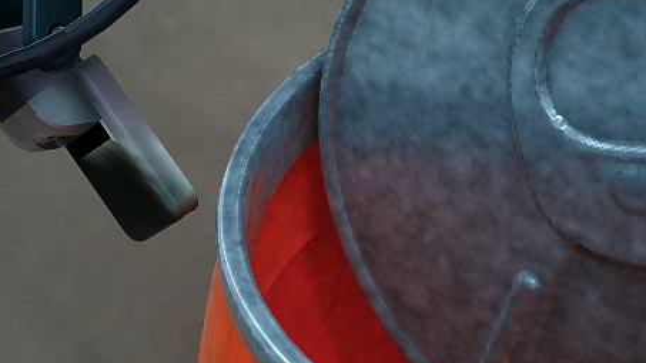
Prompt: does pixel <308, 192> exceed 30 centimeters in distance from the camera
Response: yes

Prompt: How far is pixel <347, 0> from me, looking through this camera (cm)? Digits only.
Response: 44.6

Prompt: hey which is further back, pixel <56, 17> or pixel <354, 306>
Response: pixel <354, 306>

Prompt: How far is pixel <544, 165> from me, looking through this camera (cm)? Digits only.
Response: 43.1

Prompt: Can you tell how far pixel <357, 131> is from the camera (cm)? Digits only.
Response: 45.9

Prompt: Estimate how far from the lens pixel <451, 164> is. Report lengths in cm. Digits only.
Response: 44.6

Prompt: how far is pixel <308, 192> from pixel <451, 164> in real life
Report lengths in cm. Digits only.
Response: 5.4

